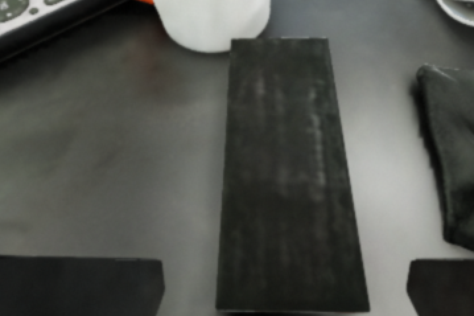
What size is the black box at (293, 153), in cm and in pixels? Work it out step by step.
Real size: about 12.5 cm
Edge pixels: (293, 37), (293, 311)
Size in pixels = 311 - 37 = 274 px
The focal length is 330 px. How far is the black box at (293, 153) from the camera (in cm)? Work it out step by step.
Distance = focal length * real size / size in pixels = 330 * 12.5 / 274 = 15.1 cm
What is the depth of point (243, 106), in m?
0.155
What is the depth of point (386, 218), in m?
0.154
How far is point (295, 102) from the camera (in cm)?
15.5
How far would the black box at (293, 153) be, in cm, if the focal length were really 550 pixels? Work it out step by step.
Distance = focal length * real size / size in pixels = 550 * 12.5 / 274 = 25.1 cm
